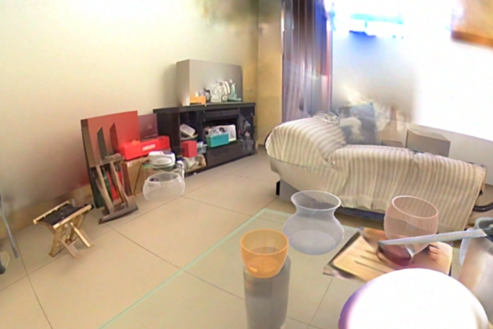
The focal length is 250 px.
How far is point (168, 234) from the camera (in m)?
1.232
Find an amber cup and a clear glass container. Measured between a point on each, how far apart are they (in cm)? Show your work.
Amber cup: at (268, 262), depth ≈ 31.7 cm
Clear glass container: at (318, 213), depth ≈ 36.3 cm
Gap in the image plane ≈ 9.6 cm
Depth gap = 36.3 - 31.7 = 4.6 cm
Total distance = √(gap in the image plane² + depth gap²) = √(9.6² + 4.6²) = 10.6 cm
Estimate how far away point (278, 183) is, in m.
1.723
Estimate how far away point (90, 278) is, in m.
0.846
